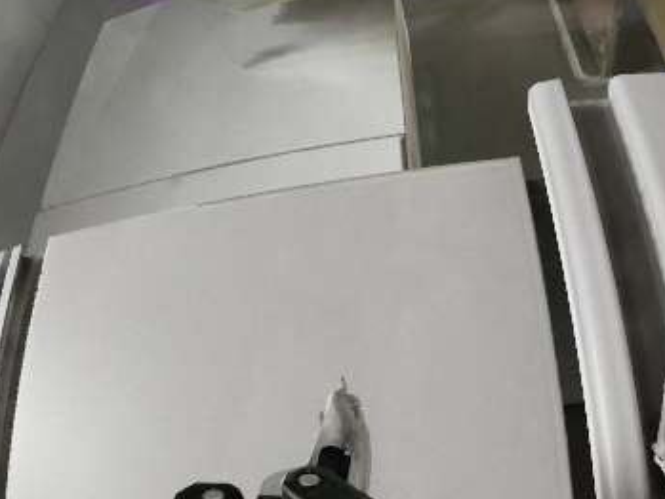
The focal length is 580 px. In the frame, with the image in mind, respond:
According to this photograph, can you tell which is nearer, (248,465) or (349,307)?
(248,465)

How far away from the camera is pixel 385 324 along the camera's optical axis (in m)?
0.234

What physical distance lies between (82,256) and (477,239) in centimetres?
20.9

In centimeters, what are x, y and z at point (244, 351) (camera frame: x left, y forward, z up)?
(3.8, 24.6, -4.4)

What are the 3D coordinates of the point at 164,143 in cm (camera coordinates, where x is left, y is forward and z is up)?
(32.6, 108.4, 20.9)

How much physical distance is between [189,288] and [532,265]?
0.157 metres

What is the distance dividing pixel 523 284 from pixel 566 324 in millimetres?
214

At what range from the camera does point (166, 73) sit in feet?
3.926

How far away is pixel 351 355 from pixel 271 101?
0.894 metres

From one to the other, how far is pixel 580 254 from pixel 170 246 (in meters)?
0.196

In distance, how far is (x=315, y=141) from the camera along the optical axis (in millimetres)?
979

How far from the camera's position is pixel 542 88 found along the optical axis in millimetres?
213

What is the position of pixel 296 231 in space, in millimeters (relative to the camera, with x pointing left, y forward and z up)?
(17, 269, 9)

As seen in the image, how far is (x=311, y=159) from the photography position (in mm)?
962

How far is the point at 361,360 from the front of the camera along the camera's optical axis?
0.753 feet

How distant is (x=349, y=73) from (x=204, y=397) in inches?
35.27

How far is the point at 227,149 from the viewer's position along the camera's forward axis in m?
1.027

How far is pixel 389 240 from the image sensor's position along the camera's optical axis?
0.254 m

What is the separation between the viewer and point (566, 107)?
0.669ft
